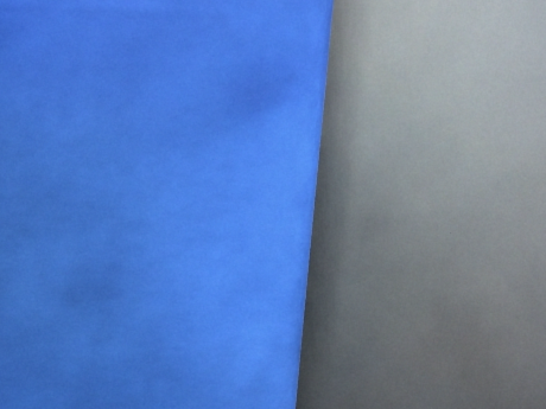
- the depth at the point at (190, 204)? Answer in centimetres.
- Approximately 11.9 cm
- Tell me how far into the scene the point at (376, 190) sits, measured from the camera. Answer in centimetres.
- Approximately 13.8 cm
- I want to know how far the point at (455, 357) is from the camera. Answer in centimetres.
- Approximately 15.5 cm
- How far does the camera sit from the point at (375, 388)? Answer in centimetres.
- Approximately 15.8 cm
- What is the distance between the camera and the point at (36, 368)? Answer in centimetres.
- Approximately 13.1 cm
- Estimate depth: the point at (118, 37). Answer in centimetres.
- Approximately 10.7 cm
